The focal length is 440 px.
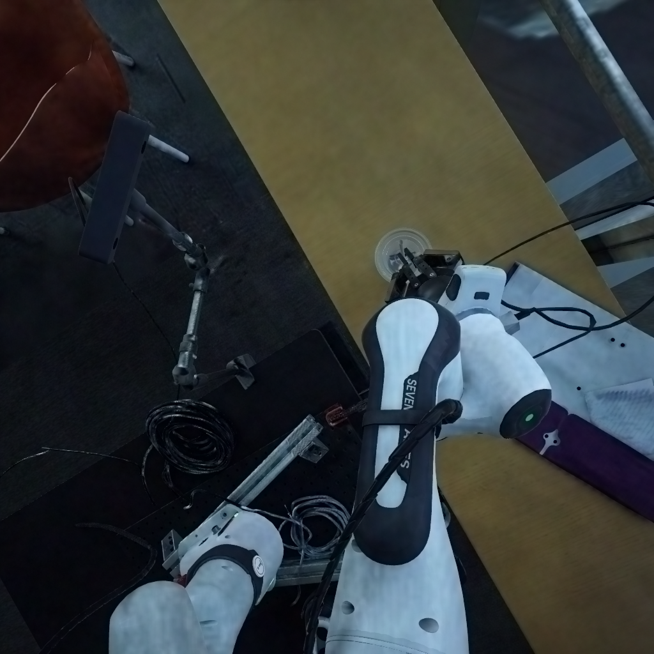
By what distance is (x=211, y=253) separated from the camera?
5.640 feet

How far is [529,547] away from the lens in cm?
87.2

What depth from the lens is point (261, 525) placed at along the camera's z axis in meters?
0.868

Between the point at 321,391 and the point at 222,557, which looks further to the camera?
the point at 321,391

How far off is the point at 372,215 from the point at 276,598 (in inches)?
32.91

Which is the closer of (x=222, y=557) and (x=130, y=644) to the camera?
(x=130, y=644)

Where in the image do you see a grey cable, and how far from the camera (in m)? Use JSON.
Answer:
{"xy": [297, 532], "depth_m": 0.915}

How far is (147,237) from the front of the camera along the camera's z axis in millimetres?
1760

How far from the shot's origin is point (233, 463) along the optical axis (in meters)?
0.966

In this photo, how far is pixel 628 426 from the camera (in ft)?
2.707

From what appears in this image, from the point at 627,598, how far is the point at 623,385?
1.353 ft

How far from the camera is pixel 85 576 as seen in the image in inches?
41.29

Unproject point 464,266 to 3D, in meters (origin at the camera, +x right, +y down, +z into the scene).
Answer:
(0.165, -0.072, 0.532)

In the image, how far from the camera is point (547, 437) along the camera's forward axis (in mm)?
855

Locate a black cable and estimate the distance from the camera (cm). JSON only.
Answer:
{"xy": [197, 471], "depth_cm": 94.4}

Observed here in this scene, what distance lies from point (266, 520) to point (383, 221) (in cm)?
63.9

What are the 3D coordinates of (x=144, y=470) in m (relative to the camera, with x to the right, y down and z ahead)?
(-0.397, 0.311, 0.963)

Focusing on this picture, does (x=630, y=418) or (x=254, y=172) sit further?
(x=254, y=172)

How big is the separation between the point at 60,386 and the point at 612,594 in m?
1.970
